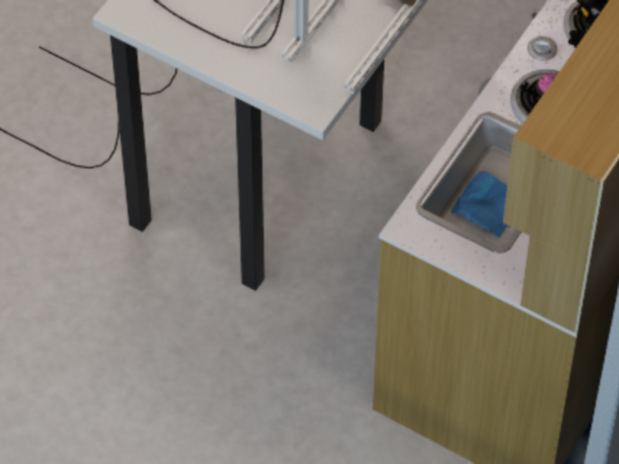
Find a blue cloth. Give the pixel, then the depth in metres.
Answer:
(477, 196), 4.489 metres

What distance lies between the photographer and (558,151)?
392.3 cm

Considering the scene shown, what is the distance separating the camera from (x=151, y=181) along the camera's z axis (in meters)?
5.176

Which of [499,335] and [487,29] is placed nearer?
[499,335]

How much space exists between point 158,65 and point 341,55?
91.9 centimetres

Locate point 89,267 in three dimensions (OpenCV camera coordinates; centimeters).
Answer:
(-44.1, 7.1, 505.9)

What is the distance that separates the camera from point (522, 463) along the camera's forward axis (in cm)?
470.8

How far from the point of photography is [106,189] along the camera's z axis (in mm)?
5165

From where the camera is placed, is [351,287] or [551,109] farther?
[351,287]

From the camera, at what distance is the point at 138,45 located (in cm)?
453.4

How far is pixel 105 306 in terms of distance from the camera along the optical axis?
5007 mm

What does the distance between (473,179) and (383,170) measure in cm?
70.0

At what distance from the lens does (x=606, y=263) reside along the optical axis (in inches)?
165.80

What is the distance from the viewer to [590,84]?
157.31 inches

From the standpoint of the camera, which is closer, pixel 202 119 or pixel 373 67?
pixel 373 67

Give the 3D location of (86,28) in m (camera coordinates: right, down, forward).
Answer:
(-0.477, -0.435, 5.399)

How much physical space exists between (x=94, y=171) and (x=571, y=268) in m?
1.388

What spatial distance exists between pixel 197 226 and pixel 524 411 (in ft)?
2.929
